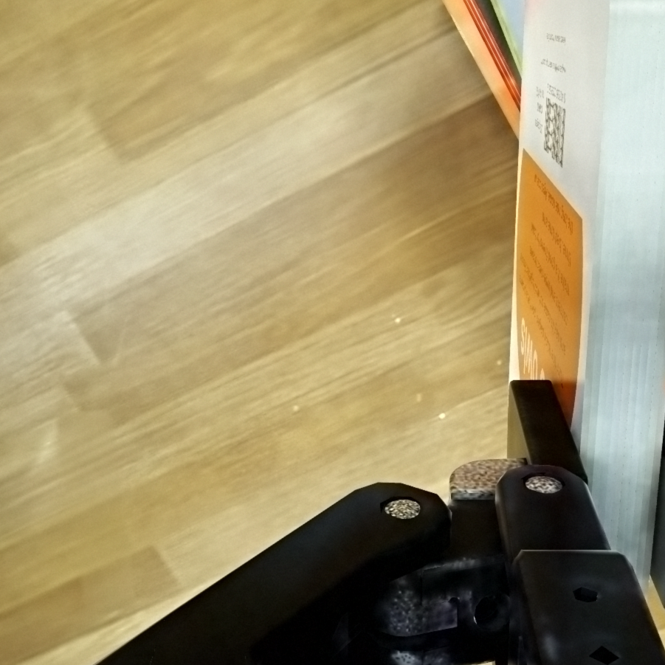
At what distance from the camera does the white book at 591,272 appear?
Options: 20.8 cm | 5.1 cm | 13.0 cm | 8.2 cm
13.0 cm
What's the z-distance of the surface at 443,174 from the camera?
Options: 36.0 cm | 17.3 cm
36.0 cm
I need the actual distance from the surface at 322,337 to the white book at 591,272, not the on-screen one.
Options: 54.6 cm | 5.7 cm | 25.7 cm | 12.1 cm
25.7 cm
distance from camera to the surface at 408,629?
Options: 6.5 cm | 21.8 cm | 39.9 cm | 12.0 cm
12.0 cm
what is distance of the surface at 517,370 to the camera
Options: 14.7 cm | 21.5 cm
21.5 cm
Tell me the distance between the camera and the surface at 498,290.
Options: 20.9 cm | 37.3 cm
37.3 cm
